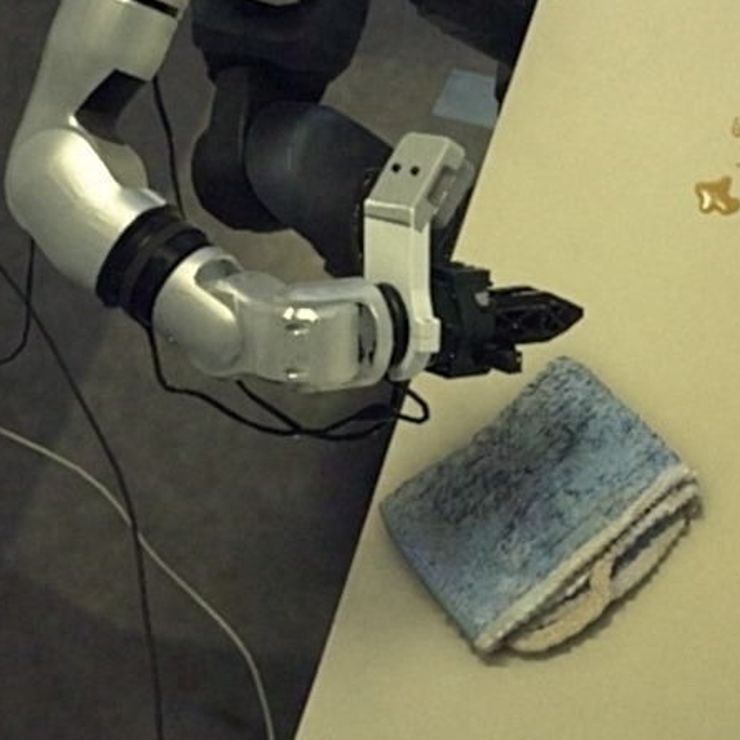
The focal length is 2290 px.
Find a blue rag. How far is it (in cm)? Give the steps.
Pixel: (569, 526)
Edge pixels: (437, 602), (649, 426)
Apparent size = sqrt((649 - 437)^2 + (602 - 426)^2) = 276 px
Actual size: about 17.1 cm
Depth = focal length * actual size / apparent size = 2290 * 17.1 / 276 = 141.9 cm
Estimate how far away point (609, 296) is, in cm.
150.0
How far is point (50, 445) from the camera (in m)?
2.29
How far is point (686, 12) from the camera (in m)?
1.60
